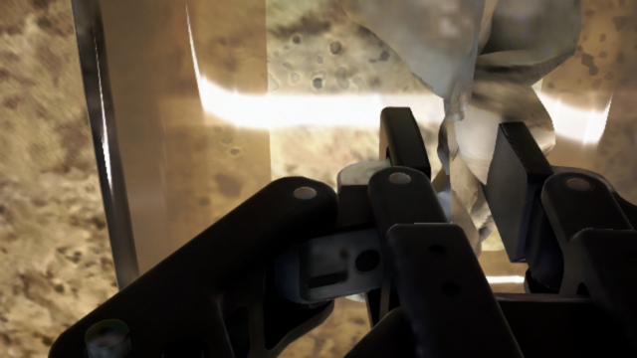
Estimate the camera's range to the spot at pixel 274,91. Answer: 22.1 centimetres
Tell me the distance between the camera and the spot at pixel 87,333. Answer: 8.2 centimetres
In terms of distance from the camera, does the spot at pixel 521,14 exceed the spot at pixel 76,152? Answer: no
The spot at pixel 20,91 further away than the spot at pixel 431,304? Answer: yes
